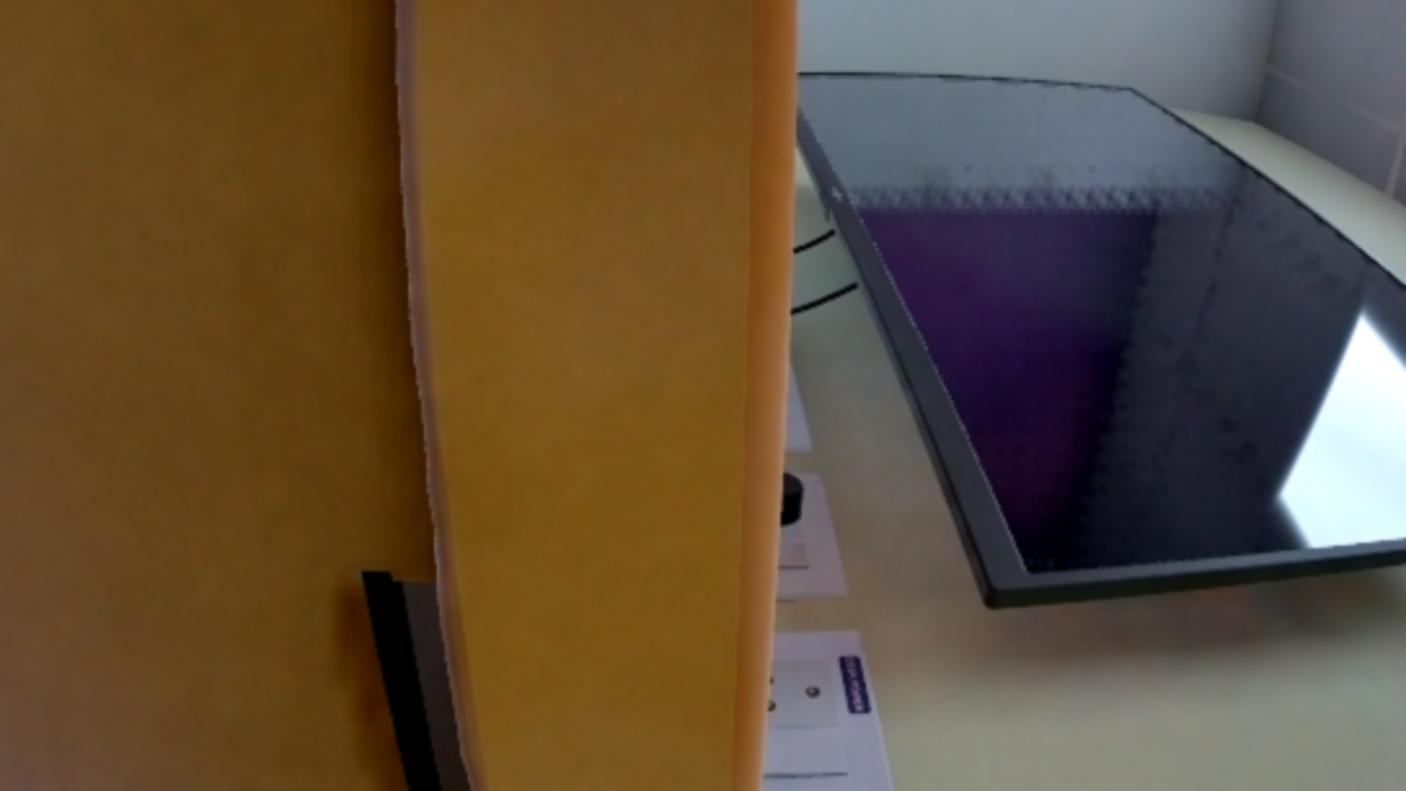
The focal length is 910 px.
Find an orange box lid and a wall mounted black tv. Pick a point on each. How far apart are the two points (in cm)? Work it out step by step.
Orange box lid: pixel (554, 489), depth ≈ 8.5 cm
Wall mounted black tv: pixel (1073, 316), depth ≈ 55.8 cm
Gap across the image ≈ 30.0 cm
Depth gap = 55.8 - 8.5 = 47.3 cm
Distance = √(gap across the image² + depth gap²) = √(30.0² + 47.3²) = 56.0 cm
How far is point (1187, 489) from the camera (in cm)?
41.7
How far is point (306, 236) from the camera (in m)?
0.086
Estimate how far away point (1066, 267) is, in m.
0.617
